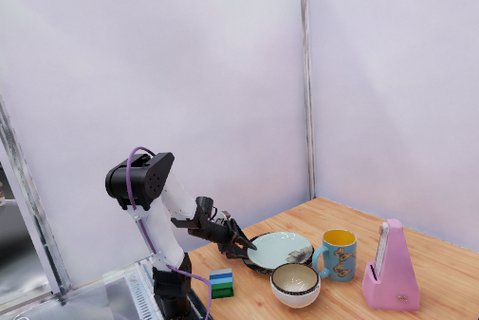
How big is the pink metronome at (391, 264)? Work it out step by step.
Real span ≈ 20.8 cm
Edge pixels: (391, 219), (391, 310)
Span in the image = 310 - 219 = 91 px
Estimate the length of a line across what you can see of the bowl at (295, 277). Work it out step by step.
Real span ≈ 11.3 cm
Edge pixels: (271, 278), (318, 278)
Span in the image = 318 - 271 = 47 px
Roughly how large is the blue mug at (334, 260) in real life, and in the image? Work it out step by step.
Real span ≈ 13.6 cm
Edge pixels: (334, 228), (334, 281)
Span in the image = 281 - 228 = 53 px
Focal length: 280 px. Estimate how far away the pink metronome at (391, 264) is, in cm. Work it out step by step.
Distance = focal length × real span / span in the image = 280 × 20.8 / 91 = 64.0 cm
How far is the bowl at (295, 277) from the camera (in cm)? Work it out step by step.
Distance = focal length × real span / span in the image = 280 × 11.3 / 47 = 67.3 cm
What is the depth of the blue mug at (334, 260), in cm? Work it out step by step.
Distance = focal length × real span / span in the image = 280 × 13.6 / 53 = 71.8 cm
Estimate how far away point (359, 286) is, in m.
0.719
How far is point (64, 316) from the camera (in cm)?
74.6
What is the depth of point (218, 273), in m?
0.787
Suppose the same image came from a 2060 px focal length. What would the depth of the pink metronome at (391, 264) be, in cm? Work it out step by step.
Distance = focal length × real span / span in the image = 2060 × 20.8 / 91 = 470.9 cm
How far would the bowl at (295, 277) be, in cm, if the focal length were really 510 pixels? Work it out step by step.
Distance = focal length × real span / span in the image = 510 × 11.3 / 47 = 122.6 cm
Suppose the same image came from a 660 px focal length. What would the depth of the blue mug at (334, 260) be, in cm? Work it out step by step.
Distance = focal length × real span / span in the image = 660 × 13.6 / 53 = 169.4 cm
